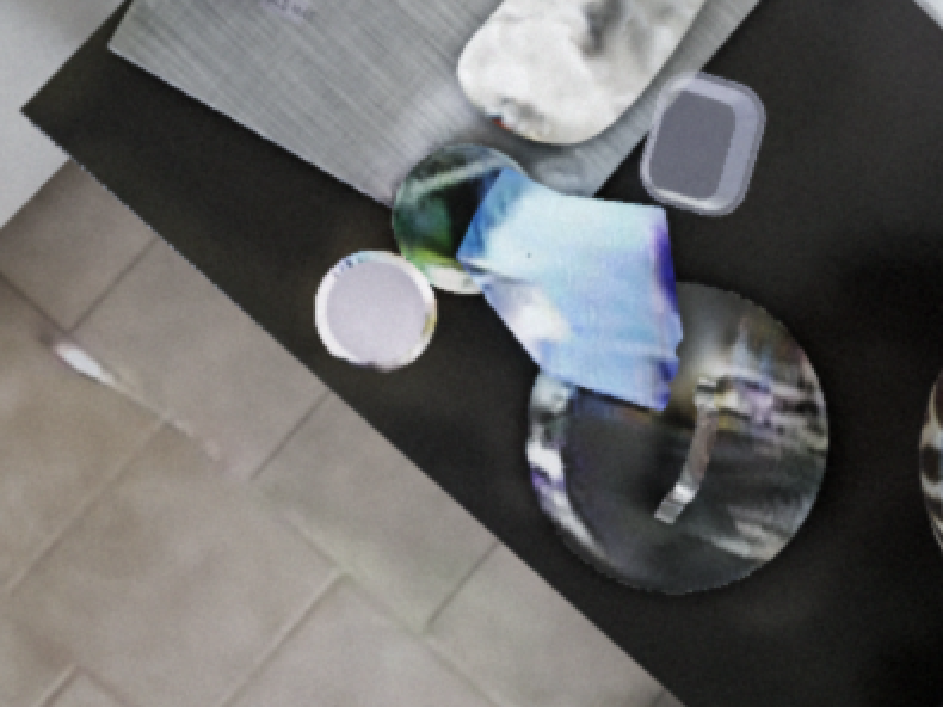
What is the width of the blue cloth? Report lengths in inches. A rough figure will do.
Answer: Looks like 6 inches.
